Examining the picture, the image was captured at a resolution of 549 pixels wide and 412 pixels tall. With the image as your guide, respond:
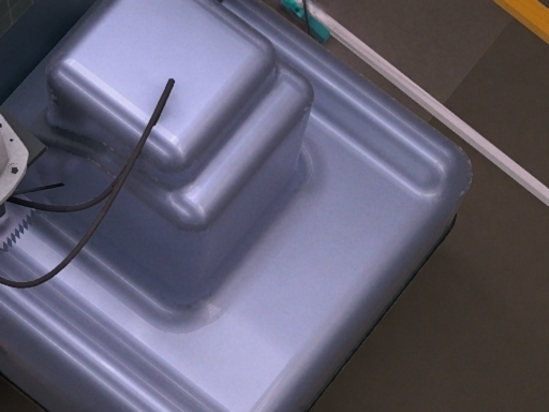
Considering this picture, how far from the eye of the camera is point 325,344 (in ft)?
8.309

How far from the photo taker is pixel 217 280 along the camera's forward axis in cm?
252.3

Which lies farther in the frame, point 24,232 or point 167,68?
point 24,232

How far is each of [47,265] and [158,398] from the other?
0.235m

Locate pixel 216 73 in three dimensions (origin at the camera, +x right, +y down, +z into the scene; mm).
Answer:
(-68, -153, 2220)

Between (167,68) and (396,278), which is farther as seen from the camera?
(396,278)

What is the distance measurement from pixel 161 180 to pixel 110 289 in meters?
0.333

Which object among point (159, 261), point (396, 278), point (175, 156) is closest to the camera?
point (175, 156)

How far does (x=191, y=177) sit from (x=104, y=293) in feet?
1.106

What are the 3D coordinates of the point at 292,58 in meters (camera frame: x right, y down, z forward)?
(0.024, -0.202, 2.634)

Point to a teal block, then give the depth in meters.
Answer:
(292,10), 3.070 meters

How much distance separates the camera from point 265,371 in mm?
2506

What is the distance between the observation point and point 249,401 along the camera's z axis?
249.1 cm

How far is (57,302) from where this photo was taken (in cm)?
250.2

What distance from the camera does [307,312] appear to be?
253.7cm

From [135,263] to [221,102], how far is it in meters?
0.370

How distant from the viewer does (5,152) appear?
7.085 feet

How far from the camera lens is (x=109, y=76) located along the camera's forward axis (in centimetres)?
220.8
